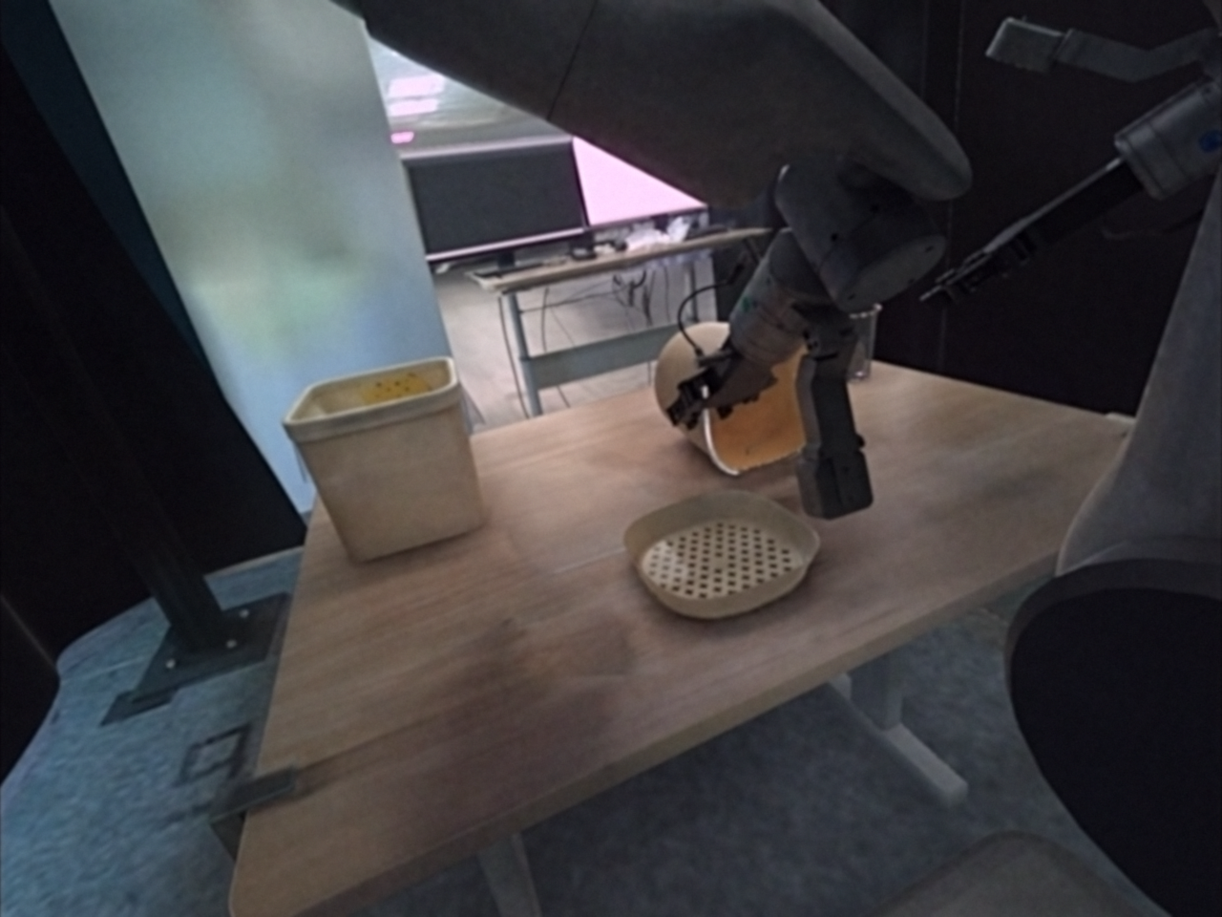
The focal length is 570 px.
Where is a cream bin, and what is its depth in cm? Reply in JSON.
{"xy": [374, 519], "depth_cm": 53.6}
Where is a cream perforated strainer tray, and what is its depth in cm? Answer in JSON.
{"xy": [675, 560], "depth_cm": 46.4}
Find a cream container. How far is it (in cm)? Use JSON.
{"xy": [410, 440], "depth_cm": 51.4}
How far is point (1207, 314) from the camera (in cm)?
12.7
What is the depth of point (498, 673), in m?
0.385
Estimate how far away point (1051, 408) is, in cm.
61.9
